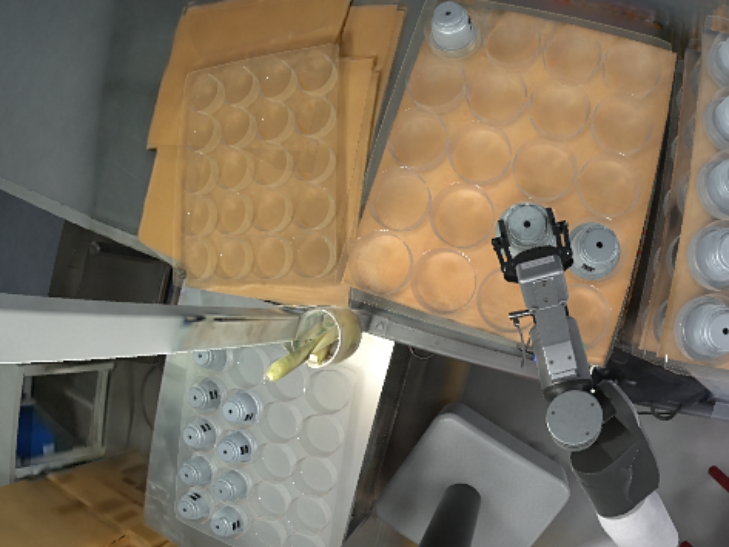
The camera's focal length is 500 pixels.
The camera sees the clear tray at pixel [281, 151] at a depth of 1.16 metres.
The camera sees point [338, 124] at a depth of 1.13 metres.
The camera sees point [147, 111] at a depth of 1.35 metres.
The camera sees point [156, 359] at a depth of 2.09 metres.
The camera sees point [113, 122] at a depth of 1.40 metres.
